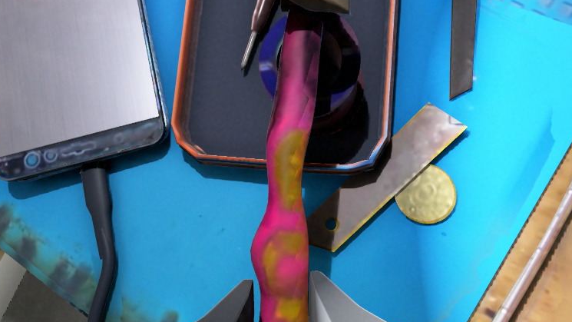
(1) Are the camera and the spot at <434, 187> separated by more than 36 centimeters? Answer yes or no.
Solution: no
(2) How far apart are the long thin rod seen at <515, 301> and the spot at <295, 297> in real space, point to point (cm)?
Solution: 9.7 centimeters
(3) How far does the pink handle seen at <285, 247> lie from the point of view of this shot (cm)?
Solution: 11.9 centimeters
(4) Distance, the dark grey strip seen at <467, 4> to the pink handle seen at <285, 247> (cm)?
Solution: 13.4 centimeters
(5) Say how far the coin seen at <438, 202> is from the grey blade seen at <421, 128>. Answer in cm.
Solution: 3.0 centimeters
